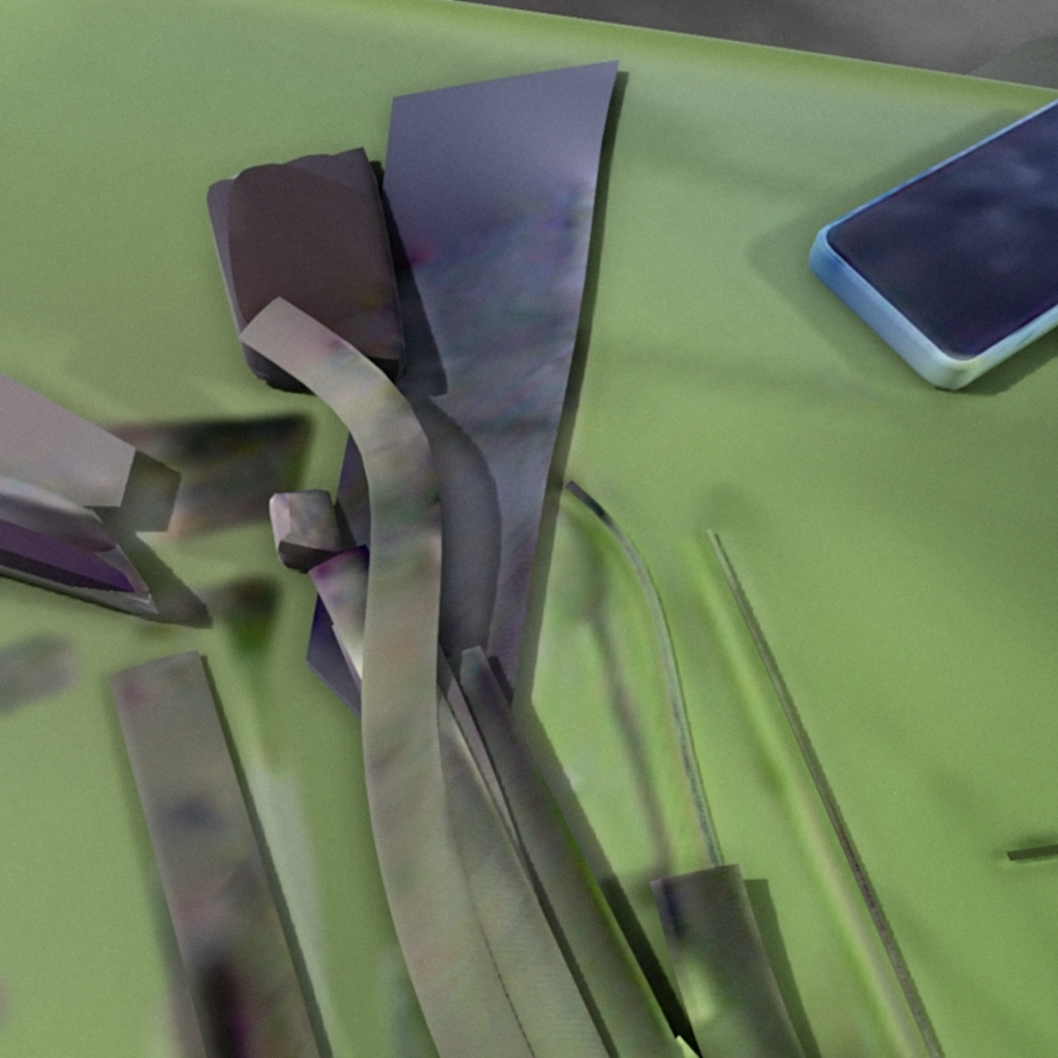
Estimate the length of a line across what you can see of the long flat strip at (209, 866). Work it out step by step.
Real span ≈ 2.5 cm
Opposite edges: (161, 880), (259, 852)
Apparent span = √((259 − 161)² + (880 − 852)²) = 102 px
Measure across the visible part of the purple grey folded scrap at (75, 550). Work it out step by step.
Real span ≈ 2.5 cm
Opposite edges: (64, 591), (89, 507)
Apparent span = √((89 − 64)² + (591 − 507)²) = 88 px
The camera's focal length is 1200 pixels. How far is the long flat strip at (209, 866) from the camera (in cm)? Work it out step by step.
Depth = focal length × real span ÷ apparent span = 1200 × 2.5 ÷ 102 = 29.4 cm
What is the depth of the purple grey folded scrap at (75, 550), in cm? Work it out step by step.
Depth = focal length × real span ÷ apparent span = 1200 × 2.5 ÷ 88 = 34.1 cm
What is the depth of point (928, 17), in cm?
175.8
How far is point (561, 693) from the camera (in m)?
0.34
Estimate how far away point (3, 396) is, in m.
0.36
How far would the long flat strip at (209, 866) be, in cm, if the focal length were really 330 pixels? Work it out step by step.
Depth = focal length × real span ÷ apparent span = 330 × 2.5 ÷ 102 = 8.1 cm
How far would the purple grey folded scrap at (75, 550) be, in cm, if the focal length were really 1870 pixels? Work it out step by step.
Depth = focal length × real span ÷ apparent span = 1870 × 2.5 ÷ 88 = 53.1 cm
